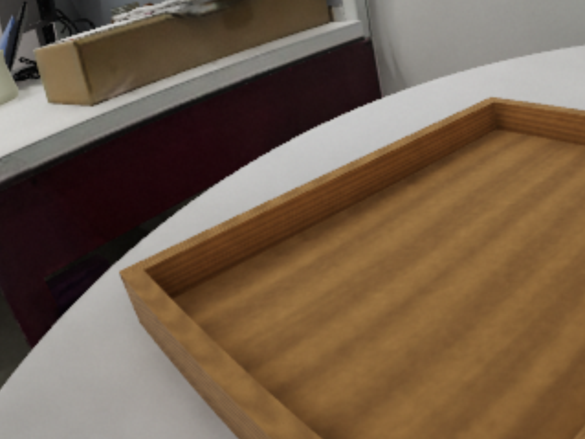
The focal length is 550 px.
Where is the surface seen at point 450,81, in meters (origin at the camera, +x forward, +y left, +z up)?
(0.448, -0.135, 0.118)

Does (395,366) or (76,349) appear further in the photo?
(76,349)

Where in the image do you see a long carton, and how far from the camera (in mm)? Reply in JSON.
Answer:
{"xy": [169, 41], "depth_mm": 684}

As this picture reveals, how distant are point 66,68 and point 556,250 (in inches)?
24.84

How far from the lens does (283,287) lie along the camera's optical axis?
0.672 ft

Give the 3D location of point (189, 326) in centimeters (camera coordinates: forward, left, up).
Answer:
(16.4, 3.1, -3.3)

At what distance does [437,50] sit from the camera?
2.768 feet

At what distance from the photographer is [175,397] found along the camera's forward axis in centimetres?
17.3

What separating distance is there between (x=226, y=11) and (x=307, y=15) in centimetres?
16.4

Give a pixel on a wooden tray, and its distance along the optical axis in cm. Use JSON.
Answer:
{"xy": [431, 144], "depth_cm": 27.4}

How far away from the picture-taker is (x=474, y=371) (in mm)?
143

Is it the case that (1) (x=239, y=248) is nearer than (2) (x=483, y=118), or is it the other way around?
(1) (x=239, y=248)

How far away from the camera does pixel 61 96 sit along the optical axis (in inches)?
27.43

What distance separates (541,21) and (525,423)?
71.7 centimetres

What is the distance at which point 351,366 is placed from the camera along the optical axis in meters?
0.158

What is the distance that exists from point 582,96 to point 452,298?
260 mm

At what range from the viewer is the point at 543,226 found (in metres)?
0.200

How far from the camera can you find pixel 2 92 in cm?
91.3

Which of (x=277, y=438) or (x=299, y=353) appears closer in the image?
(x=277, y=438)
